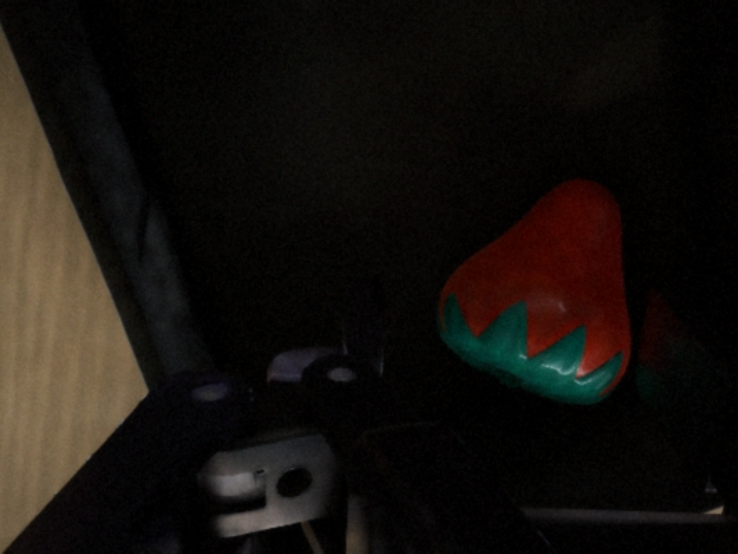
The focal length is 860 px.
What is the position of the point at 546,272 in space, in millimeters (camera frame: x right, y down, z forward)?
(37, -1, 181)

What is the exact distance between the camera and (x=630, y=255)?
0.741ft

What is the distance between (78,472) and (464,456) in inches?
1.76

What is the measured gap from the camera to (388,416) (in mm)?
113

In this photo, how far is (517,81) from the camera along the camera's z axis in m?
0.200

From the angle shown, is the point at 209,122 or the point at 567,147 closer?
the point at 209,122

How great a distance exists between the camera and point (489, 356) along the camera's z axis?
7.34 inches

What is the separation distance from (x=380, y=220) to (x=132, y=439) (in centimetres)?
11.1

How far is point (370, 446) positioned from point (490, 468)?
0.380 feet

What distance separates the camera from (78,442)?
22.8 centimetres

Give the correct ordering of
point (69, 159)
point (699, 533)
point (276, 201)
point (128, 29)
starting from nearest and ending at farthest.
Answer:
point (699, 533)
point (69, 159)
point (128, 29)
point (276, 201)

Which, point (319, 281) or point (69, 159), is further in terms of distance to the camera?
point (319, 281)

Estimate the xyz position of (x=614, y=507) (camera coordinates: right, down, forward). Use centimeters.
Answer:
(5.3, 5.0, 18.7)

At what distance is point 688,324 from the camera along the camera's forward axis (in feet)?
0.494

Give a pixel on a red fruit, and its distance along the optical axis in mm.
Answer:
(560,309), 177 mm

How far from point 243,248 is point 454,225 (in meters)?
0.052

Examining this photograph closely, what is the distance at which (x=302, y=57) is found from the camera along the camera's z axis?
187 mm

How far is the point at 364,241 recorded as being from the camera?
208 mm
